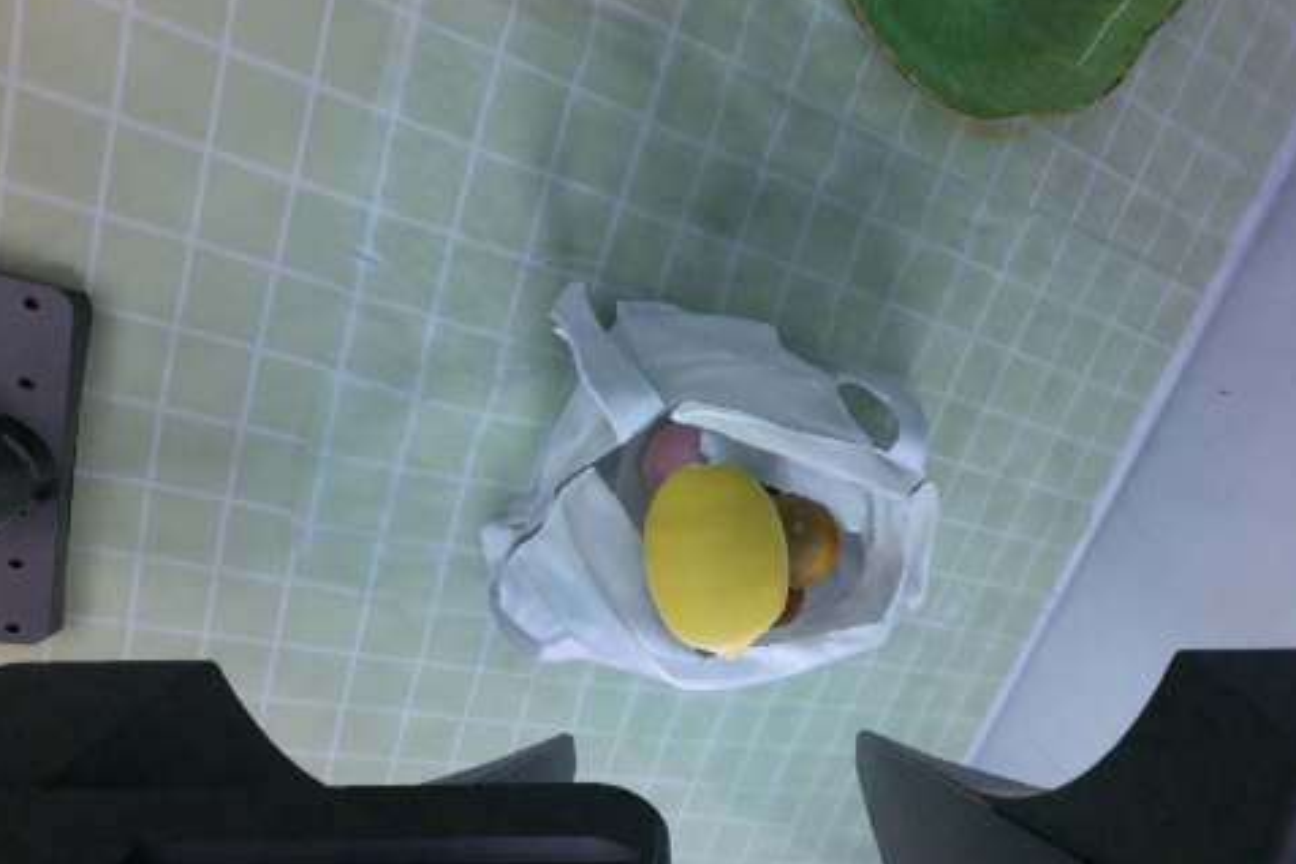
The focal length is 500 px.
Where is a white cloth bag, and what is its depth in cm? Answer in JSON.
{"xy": [539, 574], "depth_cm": 24.1}
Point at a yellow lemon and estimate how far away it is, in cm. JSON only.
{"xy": [734, 585], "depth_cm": 19.1}
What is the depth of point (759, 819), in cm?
43.3
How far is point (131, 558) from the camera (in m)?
0.280
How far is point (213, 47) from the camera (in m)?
0.231
